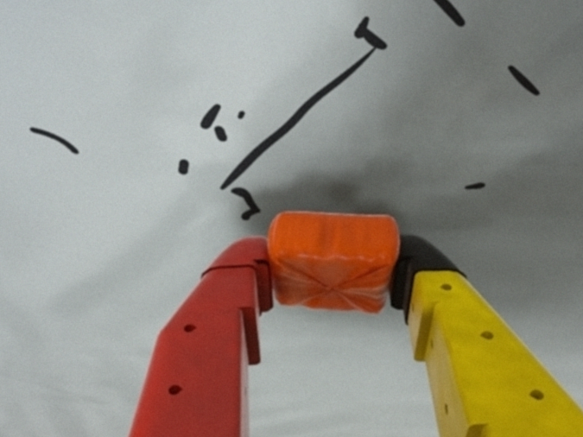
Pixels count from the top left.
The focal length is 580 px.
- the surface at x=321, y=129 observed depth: 9.8 cm.
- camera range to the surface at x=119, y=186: 11.4 cm.
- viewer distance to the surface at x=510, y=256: 12.6 cm.
